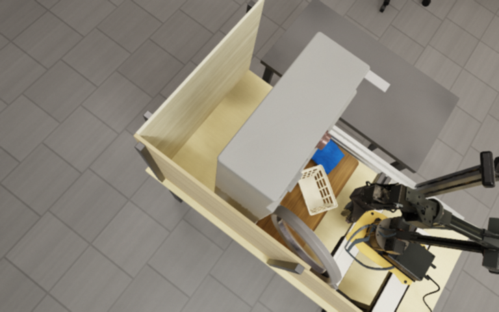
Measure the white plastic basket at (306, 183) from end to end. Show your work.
True span ~ 14.6 cm
Endpoints: (308, 168), (324, 211)
Span in pixels = sqrt((324 - 308)**2 + (211 - 168)**2) = 46 px
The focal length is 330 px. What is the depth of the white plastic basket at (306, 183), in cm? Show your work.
Distance from the camera = focal length * true span / span in pixels = 330 * 14.6 / 46 = 104.7 cm
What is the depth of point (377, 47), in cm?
149.0
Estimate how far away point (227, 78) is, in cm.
120.3
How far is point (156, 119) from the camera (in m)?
0.873
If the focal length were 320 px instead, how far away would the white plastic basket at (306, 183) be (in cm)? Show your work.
Distance from the camera = focal length * true span / span in pixels = 320 * 14.6 / 46 = 101.6 cm
